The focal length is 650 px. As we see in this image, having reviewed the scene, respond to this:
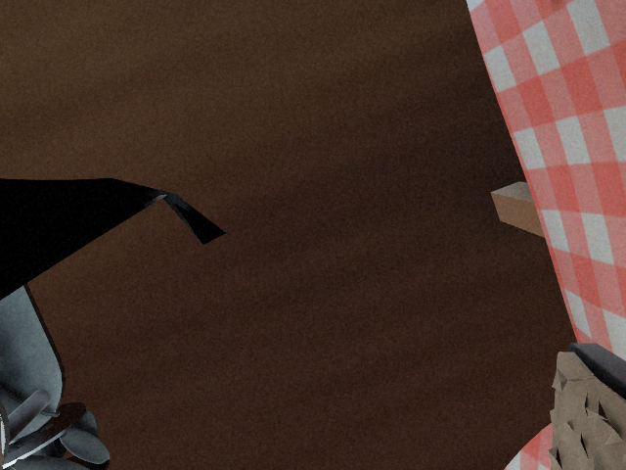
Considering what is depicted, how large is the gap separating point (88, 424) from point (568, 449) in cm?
81.3

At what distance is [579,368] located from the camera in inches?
3.36

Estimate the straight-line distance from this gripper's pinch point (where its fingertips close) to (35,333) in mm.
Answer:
692

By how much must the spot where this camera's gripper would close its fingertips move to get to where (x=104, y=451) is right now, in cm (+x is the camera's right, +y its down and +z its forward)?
(-25.1, 23.8, 70.6)

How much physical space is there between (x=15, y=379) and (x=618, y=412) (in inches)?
29.70

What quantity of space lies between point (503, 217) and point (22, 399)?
2.012 feet

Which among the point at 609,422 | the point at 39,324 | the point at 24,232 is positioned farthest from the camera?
the point at 39,324

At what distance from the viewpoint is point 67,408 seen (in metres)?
0.83

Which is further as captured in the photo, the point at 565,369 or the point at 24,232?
the point at 565,369

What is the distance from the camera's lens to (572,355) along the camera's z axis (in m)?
0.09

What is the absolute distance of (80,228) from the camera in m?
0.02

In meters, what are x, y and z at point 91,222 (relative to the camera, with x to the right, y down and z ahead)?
(-0.006, 0.000, 0.018)

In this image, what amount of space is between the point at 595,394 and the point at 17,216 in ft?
0.26

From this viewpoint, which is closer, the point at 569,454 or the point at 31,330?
the point at 569,454

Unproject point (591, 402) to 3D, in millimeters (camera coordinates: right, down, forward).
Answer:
(35, 21, 81)

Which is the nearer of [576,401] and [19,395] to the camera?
[576,401]

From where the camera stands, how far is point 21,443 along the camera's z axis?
758mm

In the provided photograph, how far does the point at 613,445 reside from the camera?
0.07 m

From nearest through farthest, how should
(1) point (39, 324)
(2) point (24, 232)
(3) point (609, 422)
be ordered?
(2) point (24, 232), (3) point (609, 422), (1) point (39, 324)

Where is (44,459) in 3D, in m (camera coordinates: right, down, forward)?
(-0.298, 0.249, 0.722)

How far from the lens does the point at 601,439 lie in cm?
7.7

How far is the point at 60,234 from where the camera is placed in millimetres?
18

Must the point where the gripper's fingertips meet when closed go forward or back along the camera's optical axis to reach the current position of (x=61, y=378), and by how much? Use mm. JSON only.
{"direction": "forward", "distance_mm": 626}

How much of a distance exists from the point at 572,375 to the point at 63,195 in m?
0.08

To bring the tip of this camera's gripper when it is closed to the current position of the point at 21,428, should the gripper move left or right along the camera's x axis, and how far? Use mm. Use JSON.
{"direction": "left", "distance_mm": 285}

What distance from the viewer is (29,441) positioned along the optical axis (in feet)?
2.47
